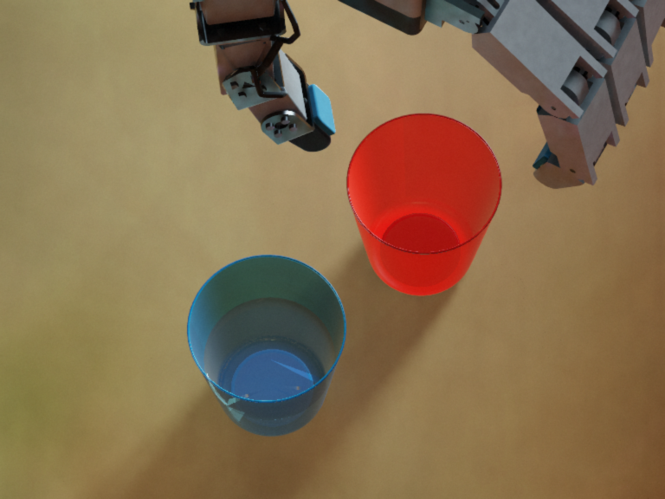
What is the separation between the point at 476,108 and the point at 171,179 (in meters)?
0.170

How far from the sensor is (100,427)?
128.1 cm

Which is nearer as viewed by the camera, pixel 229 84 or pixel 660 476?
pixel 229 84

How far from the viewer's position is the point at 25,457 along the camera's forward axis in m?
1.275

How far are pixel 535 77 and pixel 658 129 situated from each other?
0.930 ft

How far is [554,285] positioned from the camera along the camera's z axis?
131.0 cm

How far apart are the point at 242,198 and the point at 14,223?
12.2 cm

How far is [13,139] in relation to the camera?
1.347 metres

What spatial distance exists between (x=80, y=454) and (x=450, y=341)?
200 millimetres

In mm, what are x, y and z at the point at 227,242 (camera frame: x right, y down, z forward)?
(-56, -4, 1322)

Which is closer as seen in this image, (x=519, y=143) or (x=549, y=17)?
(x=549, y=17)

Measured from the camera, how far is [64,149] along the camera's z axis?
4.412 ft

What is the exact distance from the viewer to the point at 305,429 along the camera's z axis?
50.36 inches

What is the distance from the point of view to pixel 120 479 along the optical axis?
1.269m

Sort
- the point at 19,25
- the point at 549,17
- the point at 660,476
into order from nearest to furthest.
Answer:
1. the point at 549,17
2. the point at 660,476
3. the point at 19,25

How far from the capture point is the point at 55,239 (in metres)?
1.323

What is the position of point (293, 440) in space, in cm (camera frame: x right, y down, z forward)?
(-2.0, 9.8, 127.7)
